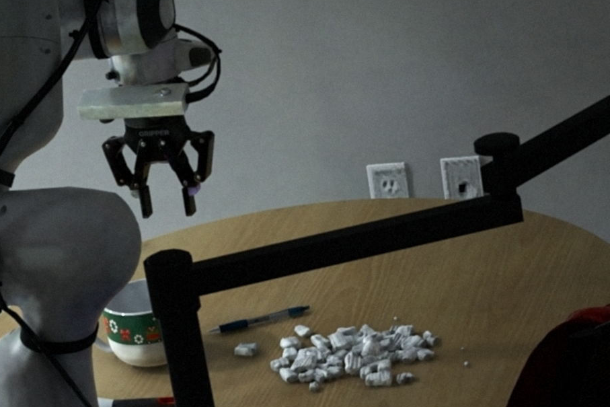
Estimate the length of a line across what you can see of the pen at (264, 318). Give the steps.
Actual size ≈ 14.3 cm
Opposite edges: (207, 331), (310, 308)
Size in pixels = sqrt((310 - 207)^2 + (331 - 308)^2) = 106 px
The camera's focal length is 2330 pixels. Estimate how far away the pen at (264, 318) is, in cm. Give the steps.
Distance = focal length * actual size / size in pixels = 2330 * 14.3 / 106 = 314.3 cm
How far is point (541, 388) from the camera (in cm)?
260.7
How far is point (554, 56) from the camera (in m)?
4.075
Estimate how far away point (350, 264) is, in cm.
325.9
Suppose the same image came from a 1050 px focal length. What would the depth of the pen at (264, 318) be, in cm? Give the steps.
Distance = focal length * actual size / size in pixels = 1050 * 14.3 / 106 = 141.7 cm
